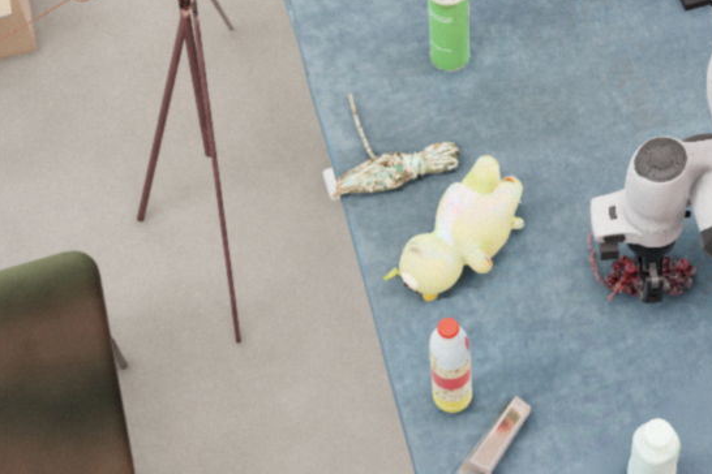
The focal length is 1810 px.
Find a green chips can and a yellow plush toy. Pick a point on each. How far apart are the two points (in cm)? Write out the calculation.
Green chips can: at (449, 31), depth ≈ 285.5 cm
Yellow plush toy: at (488, 207), depth ≈ 267.4 cm
Gap in the image plane ≈ 26.1 cm
Depth gap = 285.5 − 267.4 = 18.1 cm
Distance = √(gap in the image plane² + depth gap²) = √(26.1² + 18.1²) = 31.8 cm
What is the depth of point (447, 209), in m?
2.690
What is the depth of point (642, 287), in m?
2.675
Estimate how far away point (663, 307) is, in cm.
268.7
